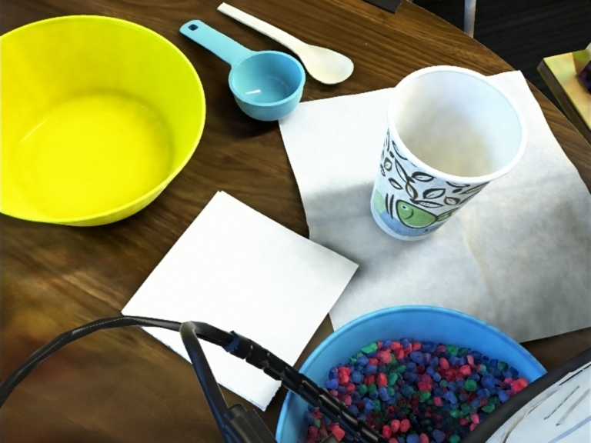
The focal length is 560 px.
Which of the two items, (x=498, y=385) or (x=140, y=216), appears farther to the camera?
(x=140, y=216)

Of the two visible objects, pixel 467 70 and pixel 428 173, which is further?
pixel 467 70

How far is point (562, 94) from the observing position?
0.827 metres

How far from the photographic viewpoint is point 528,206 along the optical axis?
1.485 feet

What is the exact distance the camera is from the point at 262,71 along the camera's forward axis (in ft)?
1.570

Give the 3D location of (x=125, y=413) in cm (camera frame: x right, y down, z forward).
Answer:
(-10.9, 12.4, 35.9)

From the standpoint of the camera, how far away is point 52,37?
0.421 metres

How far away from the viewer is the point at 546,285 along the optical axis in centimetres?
42.5

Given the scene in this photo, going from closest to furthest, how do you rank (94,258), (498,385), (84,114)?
(498,385)
(94,258)
(84,114)

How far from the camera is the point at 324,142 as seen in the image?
0.466 metres

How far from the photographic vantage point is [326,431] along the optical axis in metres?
0.332

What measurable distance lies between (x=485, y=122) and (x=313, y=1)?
0.814 feet

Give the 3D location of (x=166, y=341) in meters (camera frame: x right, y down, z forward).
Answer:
(-0.088, 0.082, 0.378)

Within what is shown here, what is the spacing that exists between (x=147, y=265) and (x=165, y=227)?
0.033 m

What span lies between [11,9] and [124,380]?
0.356 meters

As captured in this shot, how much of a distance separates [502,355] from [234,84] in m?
0.289

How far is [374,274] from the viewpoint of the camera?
416 millimetres
